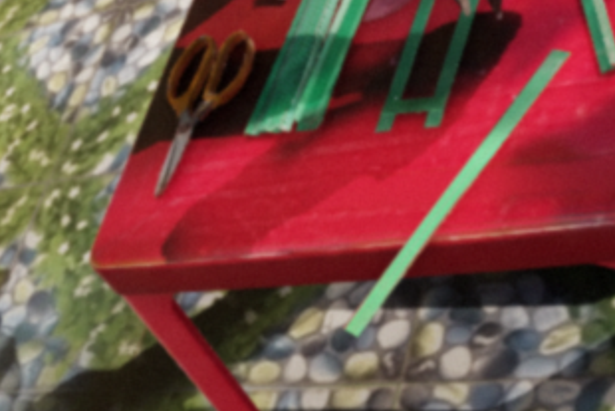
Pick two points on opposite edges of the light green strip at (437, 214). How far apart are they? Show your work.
Actual size ≈ 30.3 cm
Opposite edges: (349, 333), (560, 51)
Size in pixels = √((560 - 349)² + (333 - 51)²) = 352 px
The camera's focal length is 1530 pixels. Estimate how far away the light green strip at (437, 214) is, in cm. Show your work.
Depth = focal length × actual size / size in pixels = 1530 × 30.3 / 352 = 131.7 cm
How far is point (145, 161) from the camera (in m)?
1.595
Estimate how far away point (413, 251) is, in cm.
126.8
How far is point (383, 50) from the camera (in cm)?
146.4
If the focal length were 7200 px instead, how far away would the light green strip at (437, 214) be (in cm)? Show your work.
Depth = focal length × actual size / size in pixels = 7200 × 30.3 / 352 = 619.8 cm
